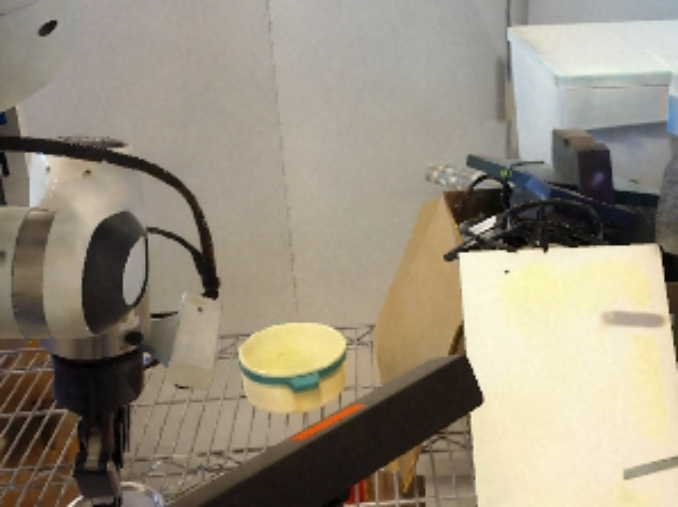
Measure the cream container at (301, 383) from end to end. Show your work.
True size ≈ 11.9 cm
Edges: (241, 368), (345, 368)
Size in the image = 345 − 241 = 104 px
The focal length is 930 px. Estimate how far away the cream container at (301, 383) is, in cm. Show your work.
Distance from the camera = focal length × true size / size in the image = 930 × 11.9 / 104 = 106.4 cm
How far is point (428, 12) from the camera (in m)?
1.75
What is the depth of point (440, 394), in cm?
48.0
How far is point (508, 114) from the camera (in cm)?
182.1
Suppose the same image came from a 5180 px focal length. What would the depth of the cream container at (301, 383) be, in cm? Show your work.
Distance from the camera = focal length × true size / size in the image = 5180 × 11.9 / 104 = 592.7 cm
